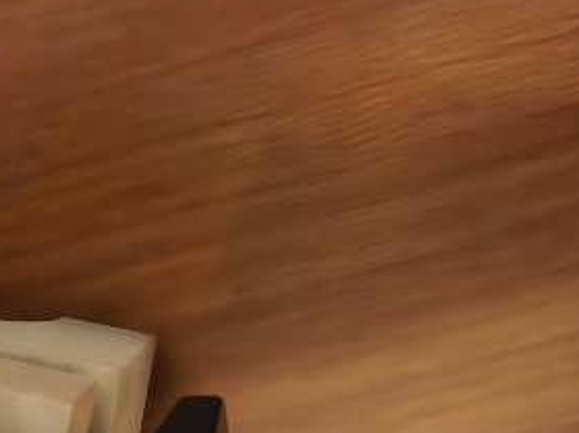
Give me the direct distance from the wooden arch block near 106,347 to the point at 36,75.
Roughly 4.5 centimeters

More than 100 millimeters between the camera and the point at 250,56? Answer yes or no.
Yes

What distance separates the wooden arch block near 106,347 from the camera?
Roughly 21.7 centimeters

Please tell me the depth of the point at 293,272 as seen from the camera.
Roughly 22.9 centimeters

